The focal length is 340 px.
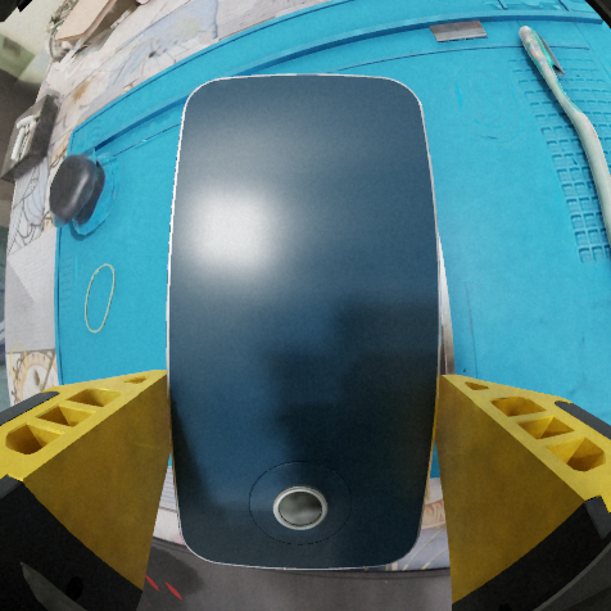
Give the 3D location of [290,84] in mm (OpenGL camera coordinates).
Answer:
(-4, 68, -90)

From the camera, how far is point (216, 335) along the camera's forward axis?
0.289 ft

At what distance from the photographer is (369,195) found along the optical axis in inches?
3.52

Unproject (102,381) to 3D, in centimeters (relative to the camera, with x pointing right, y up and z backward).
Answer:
(-5.3, -2.0, -7.7)

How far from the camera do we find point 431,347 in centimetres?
8.9

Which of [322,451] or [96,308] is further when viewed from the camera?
[96,308]

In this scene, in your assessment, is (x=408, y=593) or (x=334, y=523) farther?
(x=408, y=593)

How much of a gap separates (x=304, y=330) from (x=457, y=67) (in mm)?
171

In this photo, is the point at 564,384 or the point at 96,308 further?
the point at 96,308

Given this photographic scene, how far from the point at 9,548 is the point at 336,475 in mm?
79

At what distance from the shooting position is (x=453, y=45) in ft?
0.474

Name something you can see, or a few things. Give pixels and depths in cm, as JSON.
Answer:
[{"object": "dark rounded container", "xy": [82, 200], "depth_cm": 19.3}, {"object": "smartphone housing", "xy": [316, 182], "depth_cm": 8.9}]

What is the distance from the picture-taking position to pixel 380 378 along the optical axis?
0.088m

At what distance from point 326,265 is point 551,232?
0.386 feet

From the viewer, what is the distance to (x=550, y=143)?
0.128m

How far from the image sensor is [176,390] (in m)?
0.088

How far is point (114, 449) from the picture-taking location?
6.1cm

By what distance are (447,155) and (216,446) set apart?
15.6 centimetres
